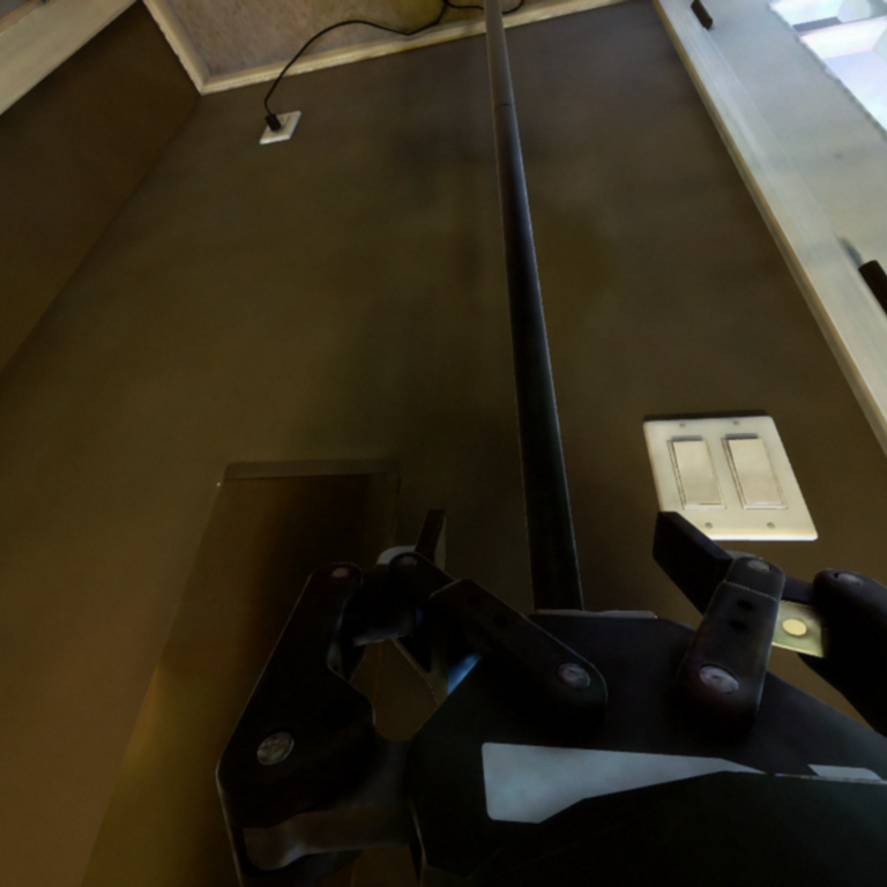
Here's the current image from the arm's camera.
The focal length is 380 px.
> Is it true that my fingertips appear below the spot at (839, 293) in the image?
yes
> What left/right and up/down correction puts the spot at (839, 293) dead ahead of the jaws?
right: 33.8 centimetres; up: 12.4 centimetres
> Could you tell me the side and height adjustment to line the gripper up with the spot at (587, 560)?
right: 6.6 centimetres; down: 10.4 centimetres
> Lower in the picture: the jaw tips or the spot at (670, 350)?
the jaw tips
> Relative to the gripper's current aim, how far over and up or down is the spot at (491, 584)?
left: 1.6 centimetres; down: 12.7 centimetres
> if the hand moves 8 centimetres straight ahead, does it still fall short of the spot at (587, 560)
yes
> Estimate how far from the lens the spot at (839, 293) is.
38.2 centimetres
